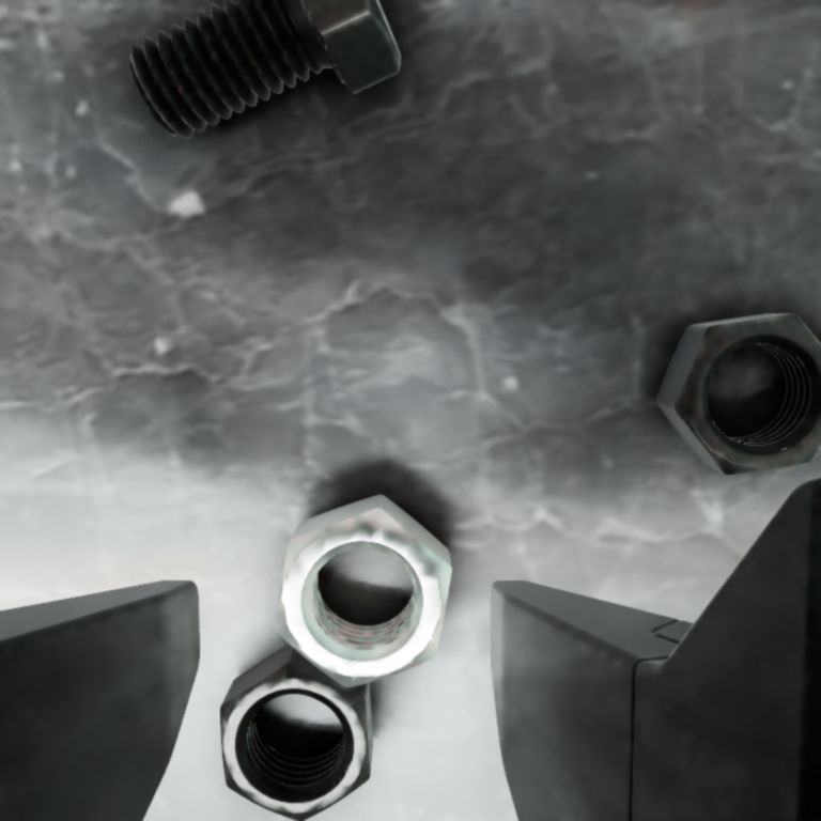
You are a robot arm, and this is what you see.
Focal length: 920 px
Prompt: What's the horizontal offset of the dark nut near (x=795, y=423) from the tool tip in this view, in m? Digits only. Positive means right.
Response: 0.06

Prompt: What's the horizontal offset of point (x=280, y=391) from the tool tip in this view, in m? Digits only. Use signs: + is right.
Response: -0.01

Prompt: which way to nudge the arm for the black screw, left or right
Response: left

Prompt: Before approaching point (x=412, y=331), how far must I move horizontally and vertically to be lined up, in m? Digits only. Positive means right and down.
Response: 0.01, -0.04

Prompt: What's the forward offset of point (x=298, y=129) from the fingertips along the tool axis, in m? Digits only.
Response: 0.03

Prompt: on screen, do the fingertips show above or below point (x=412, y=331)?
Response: below

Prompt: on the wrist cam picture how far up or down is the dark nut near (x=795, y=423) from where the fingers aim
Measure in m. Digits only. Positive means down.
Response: -0.02

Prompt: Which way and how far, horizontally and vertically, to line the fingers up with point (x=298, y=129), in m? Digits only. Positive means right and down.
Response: -0.01, -0.06

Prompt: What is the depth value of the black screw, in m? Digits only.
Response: 0.12

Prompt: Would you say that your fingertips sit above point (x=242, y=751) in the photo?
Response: yes

